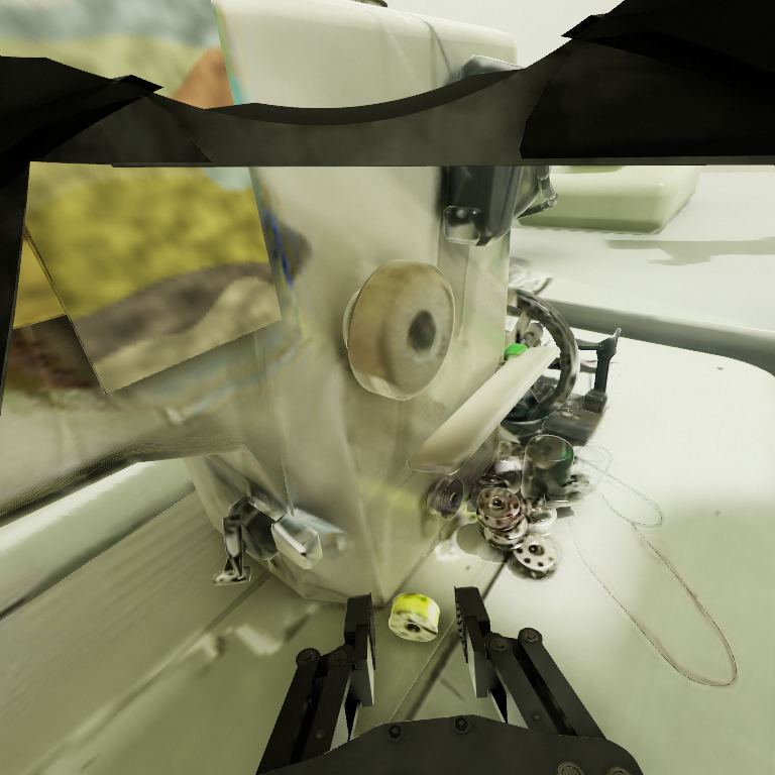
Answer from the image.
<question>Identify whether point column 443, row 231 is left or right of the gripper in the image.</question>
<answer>right</answer>
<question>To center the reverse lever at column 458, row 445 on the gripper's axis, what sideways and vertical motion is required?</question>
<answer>right by 1.7 cm and up by 6.0 cm</answer>
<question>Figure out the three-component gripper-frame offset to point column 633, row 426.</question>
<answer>right by 16.2 cm, up by 2.2 cm and forward by 13.8 cm</answer>
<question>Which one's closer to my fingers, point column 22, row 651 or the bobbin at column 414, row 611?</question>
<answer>the bobbin at column 414, row 611</answer>
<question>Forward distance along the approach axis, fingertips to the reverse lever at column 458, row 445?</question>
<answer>about 1.1 cm</answer>
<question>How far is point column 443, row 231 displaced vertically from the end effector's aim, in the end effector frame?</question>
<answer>up by 13.8 cm</answer>
